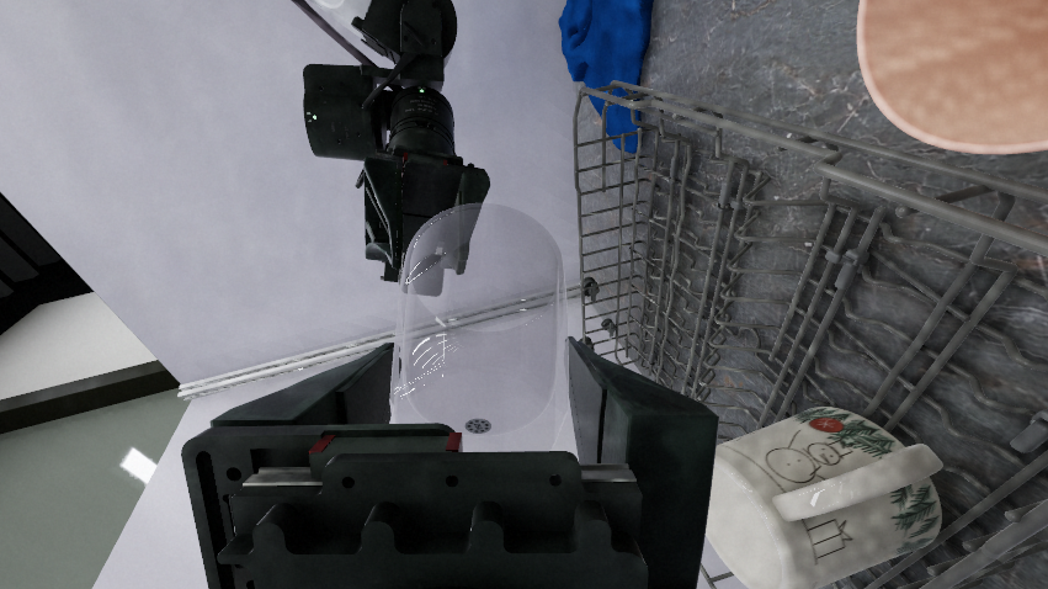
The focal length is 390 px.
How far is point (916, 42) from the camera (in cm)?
12.3
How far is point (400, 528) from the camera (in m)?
0.076
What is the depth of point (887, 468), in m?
0.210
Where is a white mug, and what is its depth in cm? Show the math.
Location: (847, 513)
Endpoints: (708, 540), (932, 452)
Apparent size = √((932 - 708)² + (540 - 452)²) = 241 px
True size ≈ 16.0 cm
Distance = focal length × true size / apparent size = 390 × 16.0 / 241 = 25.9 cm
